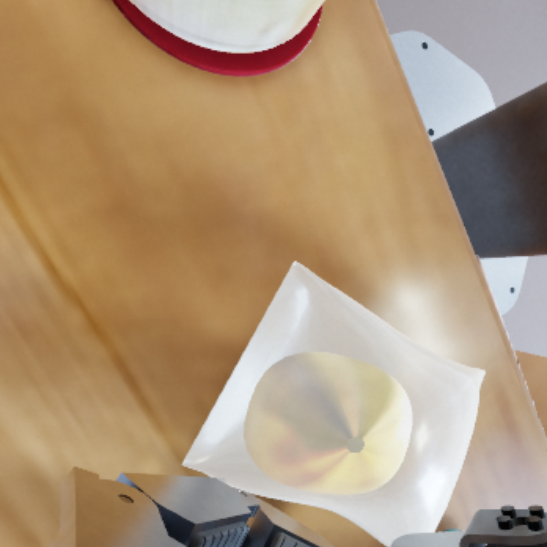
Looking through the camera, the translucent square packet @ (392,411) is about 10.6 centimetres away.
Between the point at (528,104) and the point at (124,16), the lens is nearest to the point at (124,16).
The distance between the lens and the point at (227,33) is 11.5 centimetres.
Relative to the camera, the point at (431,82) sits at a depth of 55.9 centimetres.
In this image, the depth of the point at (264,528) is roughly 10.5 centimetres.
